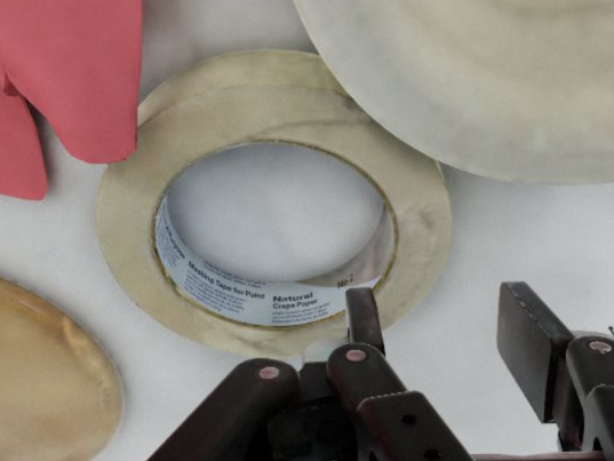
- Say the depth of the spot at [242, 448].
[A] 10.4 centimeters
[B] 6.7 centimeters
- A
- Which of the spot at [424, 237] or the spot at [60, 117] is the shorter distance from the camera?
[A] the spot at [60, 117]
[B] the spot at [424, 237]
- A
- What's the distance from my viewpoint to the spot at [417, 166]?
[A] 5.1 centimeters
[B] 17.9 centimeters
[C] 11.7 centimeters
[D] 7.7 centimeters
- B
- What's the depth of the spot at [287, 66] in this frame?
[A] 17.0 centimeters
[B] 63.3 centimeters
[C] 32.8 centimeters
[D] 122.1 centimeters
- A
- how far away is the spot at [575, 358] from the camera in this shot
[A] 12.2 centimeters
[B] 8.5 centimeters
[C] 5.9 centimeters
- A
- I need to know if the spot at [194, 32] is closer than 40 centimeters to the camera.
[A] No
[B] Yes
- B
